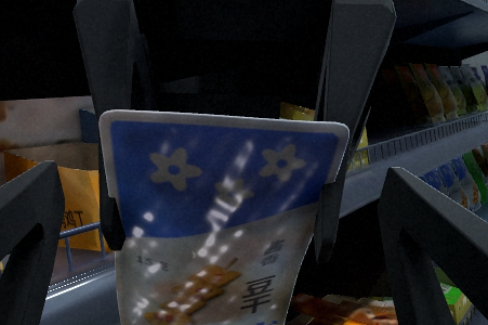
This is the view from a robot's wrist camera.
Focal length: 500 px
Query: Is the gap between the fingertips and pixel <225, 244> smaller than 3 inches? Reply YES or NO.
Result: YES
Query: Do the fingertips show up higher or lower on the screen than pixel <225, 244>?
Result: higher
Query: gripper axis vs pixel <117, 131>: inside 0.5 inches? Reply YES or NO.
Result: NO
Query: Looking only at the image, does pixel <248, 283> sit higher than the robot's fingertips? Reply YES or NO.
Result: NO
